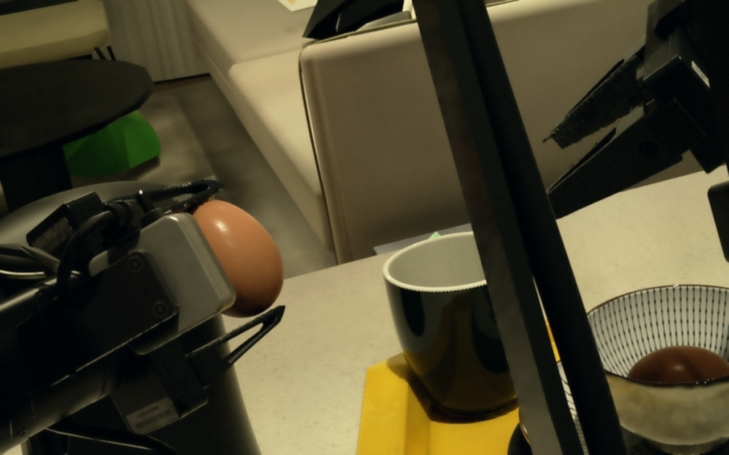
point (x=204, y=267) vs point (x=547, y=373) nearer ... Point (x=547, y=373).
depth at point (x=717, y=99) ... 0.420 m.
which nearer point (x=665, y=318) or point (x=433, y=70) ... Point (x=433, y=70).
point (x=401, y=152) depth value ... 2.587 m.
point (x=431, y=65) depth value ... 0.405 m.
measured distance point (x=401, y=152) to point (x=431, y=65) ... 2.185 m.
